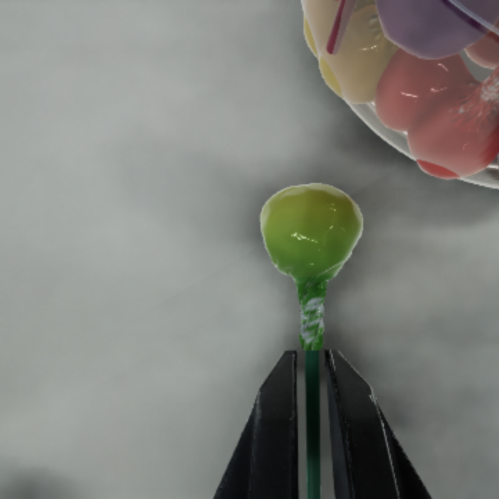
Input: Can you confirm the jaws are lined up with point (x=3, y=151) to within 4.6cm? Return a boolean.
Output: False
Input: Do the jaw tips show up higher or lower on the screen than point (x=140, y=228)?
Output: Lower
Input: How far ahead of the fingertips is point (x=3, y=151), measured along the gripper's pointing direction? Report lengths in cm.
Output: 4.5
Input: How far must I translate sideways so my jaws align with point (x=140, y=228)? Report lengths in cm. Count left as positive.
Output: 5.4
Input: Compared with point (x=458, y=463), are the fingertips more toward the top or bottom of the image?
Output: Top
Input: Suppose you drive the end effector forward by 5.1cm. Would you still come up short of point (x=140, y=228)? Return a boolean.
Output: False
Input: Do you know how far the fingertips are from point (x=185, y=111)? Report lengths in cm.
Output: 8.9
